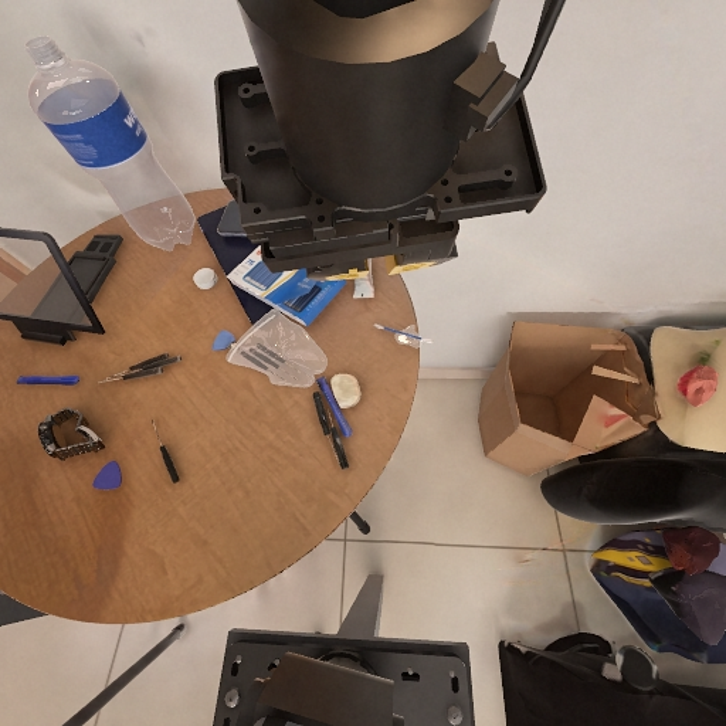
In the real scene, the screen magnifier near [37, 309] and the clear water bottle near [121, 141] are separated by 23.8 cm, point to point.
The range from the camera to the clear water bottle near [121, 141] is 38.1 cm.
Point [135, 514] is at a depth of 36.3 cm.
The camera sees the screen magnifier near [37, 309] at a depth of 44.1 cm.
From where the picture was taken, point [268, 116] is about 12.1 cm away.
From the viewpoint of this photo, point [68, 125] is 35.1 cm away.
